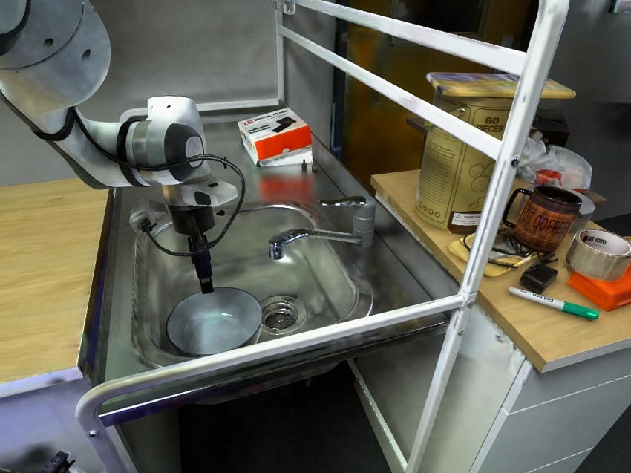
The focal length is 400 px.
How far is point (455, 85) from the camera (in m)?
0.709
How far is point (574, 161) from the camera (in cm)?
112.1
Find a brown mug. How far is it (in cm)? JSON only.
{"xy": [538, 223], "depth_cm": 75.0}
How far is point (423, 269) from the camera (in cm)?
70.6
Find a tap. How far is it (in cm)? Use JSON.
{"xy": [364, 217], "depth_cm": 77.0}
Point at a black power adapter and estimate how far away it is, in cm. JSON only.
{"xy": [537, 276], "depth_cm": 69.9}
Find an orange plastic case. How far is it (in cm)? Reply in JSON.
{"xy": [597, 292], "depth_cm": 67.5}
